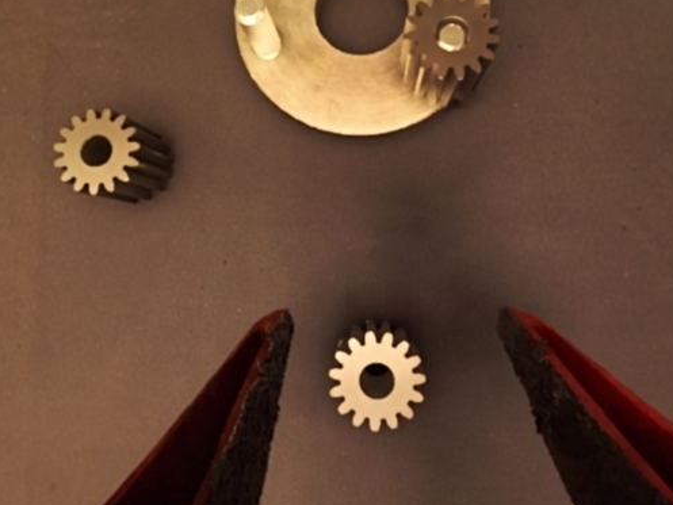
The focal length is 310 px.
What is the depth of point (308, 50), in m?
0.165
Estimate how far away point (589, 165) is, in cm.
16.4
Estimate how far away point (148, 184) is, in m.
0.157
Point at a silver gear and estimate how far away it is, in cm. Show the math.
Location: (343, 368)
Edges: (331, 395), (419, 356)
Span in pixels = sqrt((419 - 331)^2 + (395 - 356)^2) = 96 px
Actual span: about 4.2 cm
Distance from the camera = focal length * actual span / span in pixels = 310 * 4.2 / 96 = 13.6 cm
